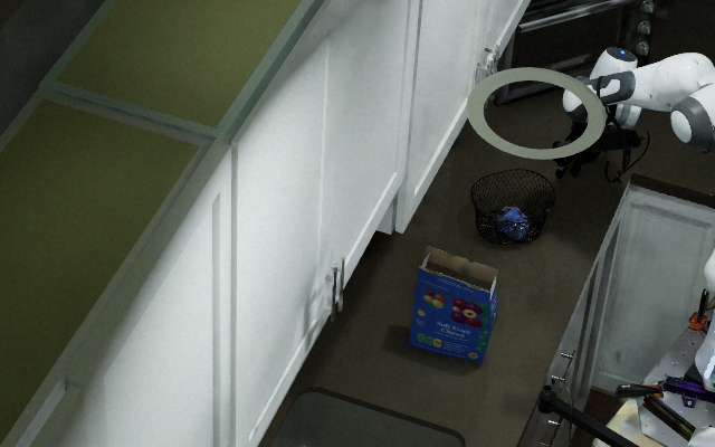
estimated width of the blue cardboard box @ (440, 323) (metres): 0.18
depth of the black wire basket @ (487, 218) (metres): 4.56
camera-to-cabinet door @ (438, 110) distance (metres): 4.02
